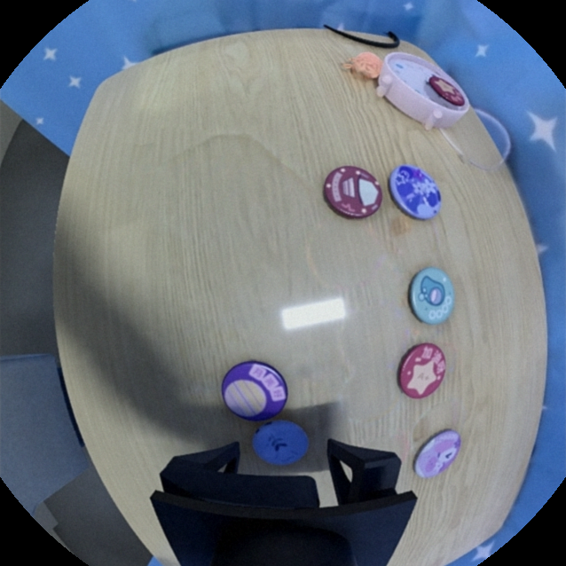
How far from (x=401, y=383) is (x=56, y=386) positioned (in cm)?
38.1

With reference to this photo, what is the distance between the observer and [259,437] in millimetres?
158

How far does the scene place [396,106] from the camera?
0.204 m

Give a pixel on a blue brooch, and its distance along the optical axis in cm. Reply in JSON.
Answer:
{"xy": [429, 294], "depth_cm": 17.2}

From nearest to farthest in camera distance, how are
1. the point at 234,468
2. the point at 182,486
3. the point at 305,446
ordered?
the point at 182,486 → the point at 234,468 → the point at 305,446

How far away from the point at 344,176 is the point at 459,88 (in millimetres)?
250

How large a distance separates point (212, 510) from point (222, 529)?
0.035 ft

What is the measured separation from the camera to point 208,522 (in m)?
0.052

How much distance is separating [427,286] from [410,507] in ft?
0.538

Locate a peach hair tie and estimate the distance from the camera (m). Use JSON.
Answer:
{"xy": [369, 60], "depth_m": 0.183}

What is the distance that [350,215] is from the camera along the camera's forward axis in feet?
0.589

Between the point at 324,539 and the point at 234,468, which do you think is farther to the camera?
the point at 234,468

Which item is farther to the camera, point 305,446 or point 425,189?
point 425,189

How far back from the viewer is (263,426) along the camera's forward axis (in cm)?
16.0

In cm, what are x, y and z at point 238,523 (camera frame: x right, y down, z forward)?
(-1.6, 8.6, 5.2)

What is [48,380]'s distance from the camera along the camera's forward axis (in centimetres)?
16.6

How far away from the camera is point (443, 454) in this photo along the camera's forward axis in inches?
6.03

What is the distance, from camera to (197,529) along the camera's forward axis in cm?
5.1

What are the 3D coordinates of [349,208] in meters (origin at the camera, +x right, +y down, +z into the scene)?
(0.054, -0.060, 0.180)
